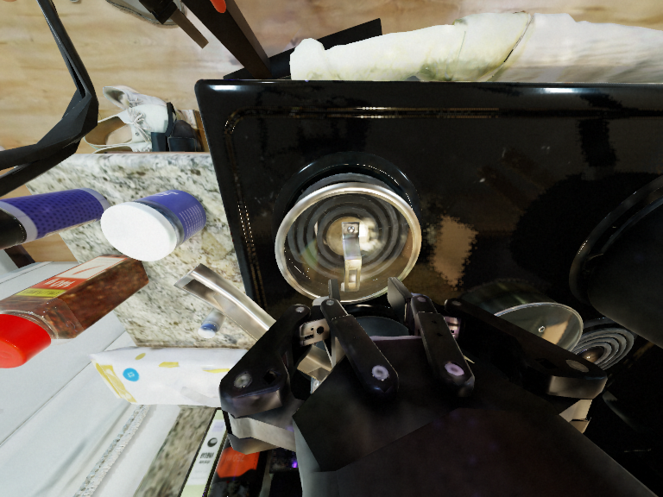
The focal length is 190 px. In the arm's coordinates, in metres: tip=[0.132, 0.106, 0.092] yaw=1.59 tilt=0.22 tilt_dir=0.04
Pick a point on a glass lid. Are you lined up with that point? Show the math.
Glass lid: pixel (334, 229)
Going straight down, the gripper lands at: (356, 268)
Error right in the image ≈ -0.020 m
Error up in the image ≈ 0.031 m
Image right, in the arm's axes = (cos(yaw), sin(yaw)) = (cos(1.59), sin(1.59)) = (-0.019, 1.000)
Image up, in the arm's axes = (-sin(yaw), cos(yaw)) = (-1.000, -0.019)
Move = error right × image right + error up × image up = -0.020 × (-0.019, 1.000) + 0.031 × (-1.000, -0.019) = (-0.031, -0.021) m
Goal = tip + move = (0.132, 0.106) + (-0.031, -0.021) = (0.101, 0.085) m
Length of the move = √((-0.031)² + (-0.021)²) = 0.037 m
Lined up (within 0.02 m)? 0.037 ≥ 0.02, so no
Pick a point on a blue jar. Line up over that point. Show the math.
Blue jar: pixel (194, 219)
Going straight down, the gripper lands at: (356, 268)
Error right in the image ≈ -0.200 m
Error up in the image ≈ 0.032 m
Image right, in the arm's axes = (cos(yaw), sin(yaw)) = (cos(1.59), sin(1.59)) = (-0.019, 1.000)
Image up, in the arm's axes = (-sin(yaw), cos(yaw)) = (-1.000, -0.019)
Move = error right × image right + error up × image up = -0.200 × (-0.019, 1.000) + 0.032 × (-1.000, -0.019) = (-0.028, -0.201) m
Goal = tip + move = (0.132, 0.106) + (-0.028, -0.201) = (0.104, -0.095) m
Length of the move = √((-0.028)² + (-0.201)²) = 0.203 m
Lined up before moving (within 0.02 m)? 0.203 ≥ 0.02, so no
